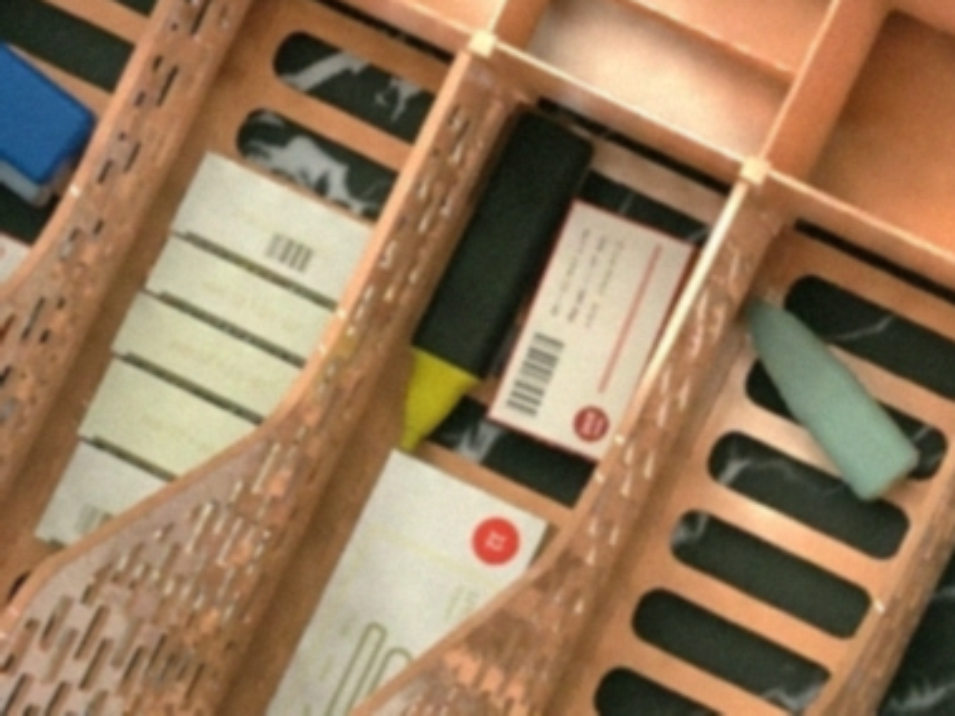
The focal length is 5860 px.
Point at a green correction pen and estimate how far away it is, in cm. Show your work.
Pixel: (822, 386)
Edge pixels: (750, 302), (895, 483)
Size in the image = √((895 - 750)² + (483 - 302)²) = 232 px
True size ≈ 6.5 cm
Distance from the camera = focal length × true size / size in the image = 5860 × 6.5 / 232 = 164.2 cm
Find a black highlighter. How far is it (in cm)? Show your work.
Pixel: (487, 278)
Edge pixels: (405, 448), (561, 126)
Size in the image = √((561 - 405)² + (448 - 126)²) = 358 px
True size ≈ 9.9 cm
Distance from the camera = focal length × true size / size in the image = 5860 × 9.9 / 358 = 162.1 cm
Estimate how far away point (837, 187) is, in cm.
163.1
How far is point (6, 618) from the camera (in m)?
1.361
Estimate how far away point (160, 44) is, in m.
1.579
